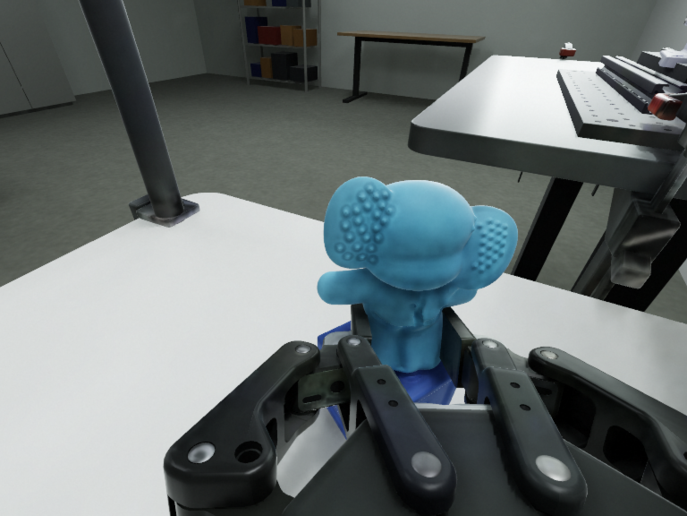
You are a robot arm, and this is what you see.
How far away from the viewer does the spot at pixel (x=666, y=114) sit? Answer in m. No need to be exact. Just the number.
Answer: 0.26
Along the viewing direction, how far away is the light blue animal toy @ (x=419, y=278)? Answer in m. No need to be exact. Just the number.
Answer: 0.12
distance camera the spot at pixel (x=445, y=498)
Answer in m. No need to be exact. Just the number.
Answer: 0.06
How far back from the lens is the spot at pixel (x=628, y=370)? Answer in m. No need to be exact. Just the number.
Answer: 0.23
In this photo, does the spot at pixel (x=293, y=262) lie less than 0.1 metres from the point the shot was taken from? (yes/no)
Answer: no
